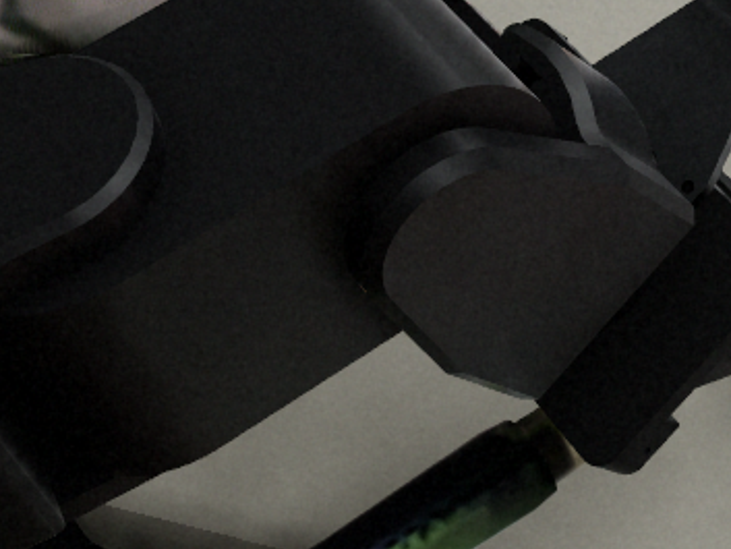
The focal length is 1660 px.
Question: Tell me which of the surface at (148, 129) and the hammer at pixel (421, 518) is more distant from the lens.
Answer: the hammer at pixel (421, 518)

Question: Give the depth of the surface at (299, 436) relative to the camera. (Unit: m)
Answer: 0.541m

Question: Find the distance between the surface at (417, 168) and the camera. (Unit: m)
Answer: 0.297m

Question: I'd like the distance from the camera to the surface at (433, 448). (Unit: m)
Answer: 0.530m

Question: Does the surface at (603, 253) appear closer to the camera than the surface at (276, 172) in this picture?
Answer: no

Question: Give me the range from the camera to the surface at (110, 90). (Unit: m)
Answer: 0.295m

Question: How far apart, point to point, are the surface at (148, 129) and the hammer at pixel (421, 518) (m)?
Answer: 0.180m

